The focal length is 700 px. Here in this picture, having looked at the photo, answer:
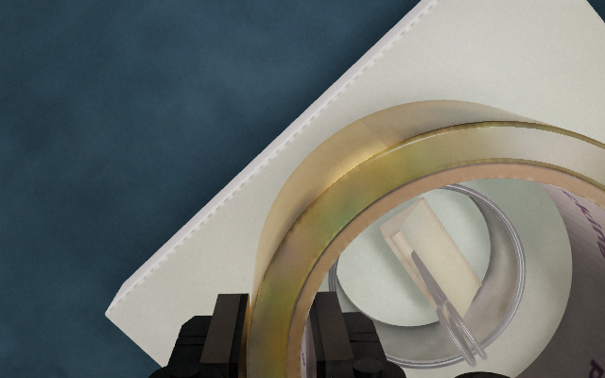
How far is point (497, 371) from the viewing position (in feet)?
0.681

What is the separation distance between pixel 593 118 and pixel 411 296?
2.75 inches

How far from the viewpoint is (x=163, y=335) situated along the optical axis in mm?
201

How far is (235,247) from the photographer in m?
0.196

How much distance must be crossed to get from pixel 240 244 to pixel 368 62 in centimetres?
6.1

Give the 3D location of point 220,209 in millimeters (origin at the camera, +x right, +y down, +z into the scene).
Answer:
(-23, 6, 194)

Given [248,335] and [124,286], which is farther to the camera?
[124,286]

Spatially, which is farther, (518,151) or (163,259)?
(163,259)

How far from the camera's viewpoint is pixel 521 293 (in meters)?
0.180

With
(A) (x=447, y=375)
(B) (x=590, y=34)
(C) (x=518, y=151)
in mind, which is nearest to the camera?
(C) (x=518, y=151)

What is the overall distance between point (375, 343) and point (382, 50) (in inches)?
3.28

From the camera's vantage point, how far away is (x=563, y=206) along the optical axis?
0.594 ft

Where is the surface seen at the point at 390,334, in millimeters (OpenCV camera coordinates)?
(25, 41, 198)

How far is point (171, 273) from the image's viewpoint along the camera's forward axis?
0.647 feet

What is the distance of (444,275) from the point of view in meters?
0.187

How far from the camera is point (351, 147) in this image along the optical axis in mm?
153

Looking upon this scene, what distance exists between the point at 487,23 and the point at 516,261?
2.47 inches
